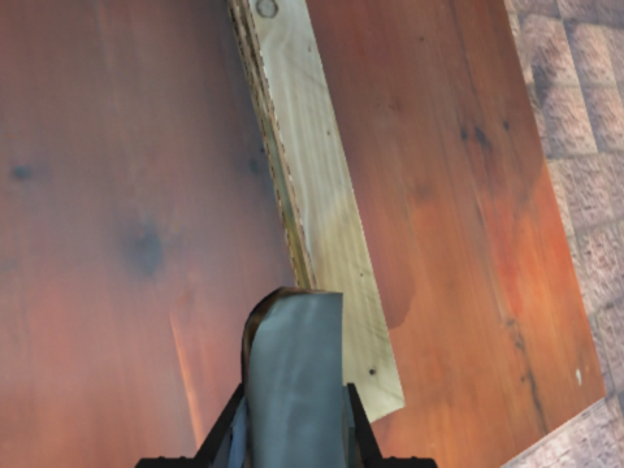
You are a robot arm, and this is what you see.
Which object lies further away from the lens, pixel (256, 74) or pixel (352, 412)?
Probably pixel (256, 74).
Does pixel (229, 414) appear deeper in the image than the pine plank seen at (248, 40)? Reply YES or NO.
NO
Would you say pixel (311, 165) sits under 10 centimetres away from the camera? Reply YES or NO.
NO
